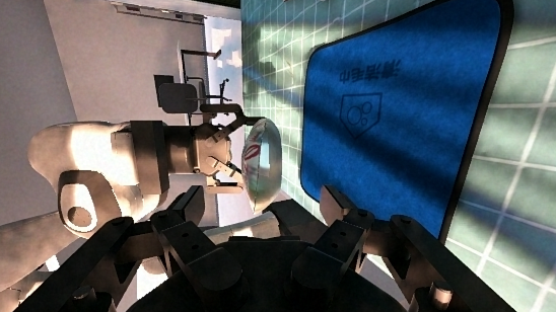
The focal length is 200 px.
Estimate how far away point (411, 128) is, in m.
0.242
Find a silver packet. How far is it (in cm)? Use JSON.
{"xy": [264, 147], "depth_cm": 17.4}
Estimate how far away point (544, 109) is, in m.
0.156
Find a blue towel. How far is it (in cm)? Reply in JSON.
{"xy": [387, 119], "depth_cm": 26.8}
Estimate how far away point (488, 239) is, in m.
0.194
